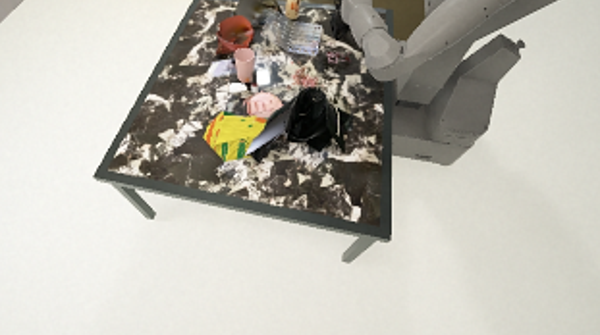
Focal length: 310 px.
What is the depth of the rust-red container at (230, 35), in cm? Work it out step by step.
Actual span ≈ 17.7 cm
Edge pixels: (216, 34), (254, 34)
Span in pixels = 254 - 216 = 38 px
Depth = focal length × actual span / span in pixels = 310 × 17.7 / 38 = 144.4 cm
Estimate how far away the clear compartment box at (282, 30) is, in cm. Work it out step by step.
Actual span ≈ 25.5 cm
Edge pixels: (264, 24), (316, 42)
Span in pixels = √((316 - 264)² + (42 - 24)²) = 55 px
Depth = focal length × actual span / span in pixels = 310 × 25.5 / 55 = 143.7 cm
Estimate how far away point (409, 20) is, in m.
2.076
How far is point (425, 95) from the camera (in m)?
1.467
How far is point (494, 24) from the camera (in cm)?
110.2
